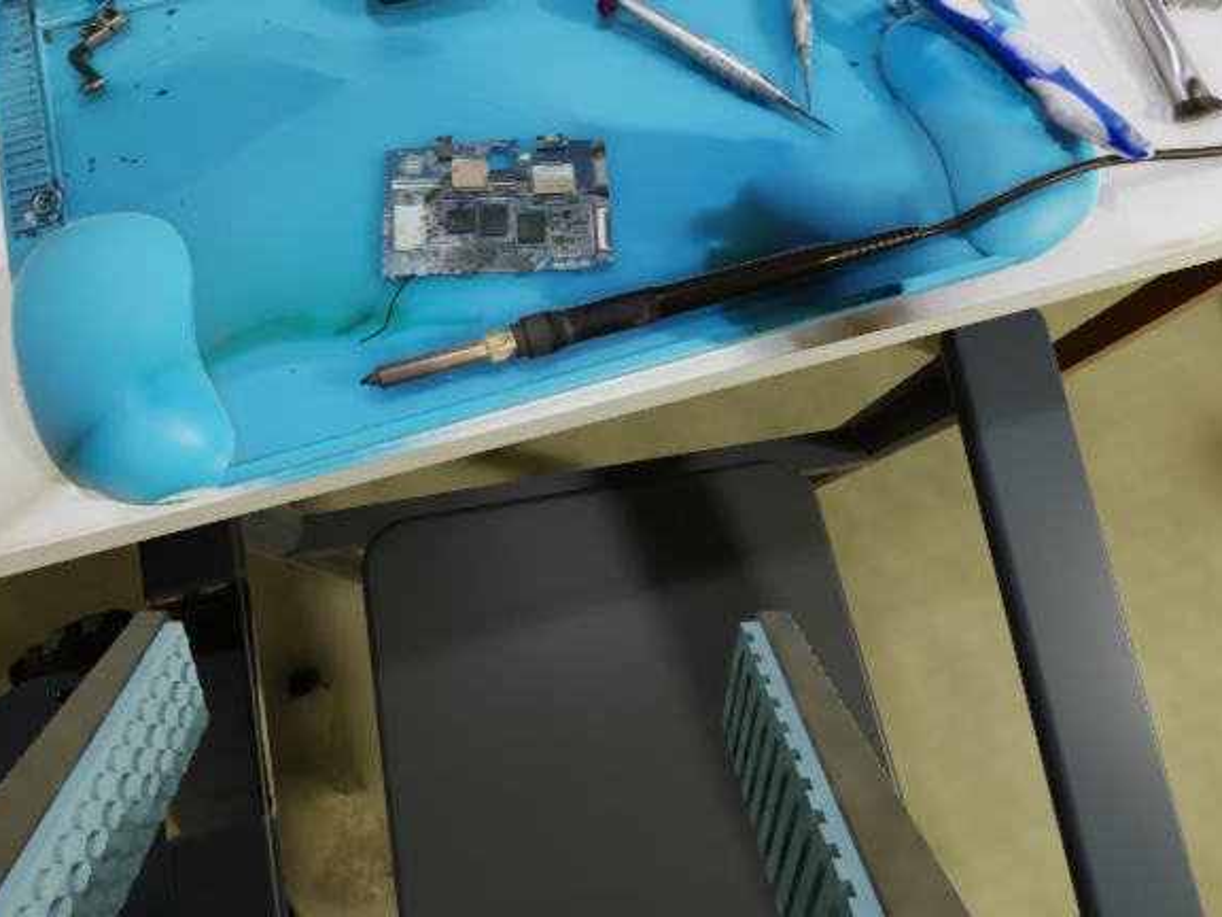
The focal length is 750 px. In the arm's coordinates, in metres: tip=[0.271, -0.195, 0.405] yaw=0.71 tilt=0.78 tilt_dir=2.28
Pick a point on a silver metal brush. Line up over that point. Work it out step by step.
Silver metal brush: pixel (1155, 39)
Going straight down, the gripper lands at: (508, 662)
Gap right in the image ≈ 0.288 m
Gap up in the image ≈ 0.259 m
Image right, in the arm's axes = (cos(yaw), sin(yaw)) = (cos(0.71), sin(0.71)) = (0.758, 0.652)
Image up, in the arm's axes = (-sin(yaw), cos(yaw)) = (-0.652, 0.758)
Move = gap right · image right + gap up · image up = 0.288 · (0.758, 0.652) + 0.259 · (-0.652, 0.758) = (0.049, 0.384) m
Goal = tip + move = (0.271, -0.195) + (0.049, 0.384) = (0.320, 0.189) m
Distance to move = √(0.049² + 0.384²) = 0.387 m
Lined up to begin with (within 0.02 m)? 0.387 ≥ 0.02, so no
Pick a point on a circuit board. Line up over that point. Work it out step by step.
Circuit board: pixel (550, 206)
Going straight down, the gripper lands at: (508, 662)
Gap right in the image ≈ 0.022 m
Gap up in the image ≈ 0.175 m
Image right, in the arm's axes = (cos(yaw), sin(yaw)) = (cos(0.71), sin(0.71)) = (0.758, 0.652)
Image up, in the arm's axes = (-sin(yaw), cos(yaw)) = (-0.652, 0.758)
Move = gap right · image right + gap up · image up = 0.022 · (0.758, 0.652) + 0.175 · (-0.652, 0.758) = (-0.097, 0.147) m
Goal = tip + move = (0.271, -0.195) + (-0.097, 0.147) = (0.174, -0.048) m
Distance to move = √((-0.097)² + 0.147²) = 0.176 m
Lined up to begin with (within 0.02 m)? 0.176 ≥ 0.02, so no
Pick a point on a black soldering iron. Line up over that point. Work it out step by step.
Black soldering iron: pixel (601, 313)
Going straight down, the gripper lands at: (508, 662)
Gap right in the image ≈ 0.040 m
Gap up in the image ≈ 0.121 m
Image right, in the arm's axes = (cos(yaw), sin(yaw)) = (cos(0.71), sin(0.71)) = (0.758, 0.652)
Image up, in the arm's axes = (-sin(yaw), cos(yaw)) = (-0.652, 0.758)
Move = gap right · image right + gap up · image up = 0.040 · (0.758, 0.652) + 0.121 · (-0.652, 0.758) = (-0.049, 0.118) m
Goal = tip + move = (0.271, -0.195) + (-0.049, 0.118) = (0.222, -0.077) m
Distance to move = √((-0.049)² + 0.118²) = 0.128 m
Lined up to begin with (within 0.02 m)? 0.128 ≥ 0.02, so no
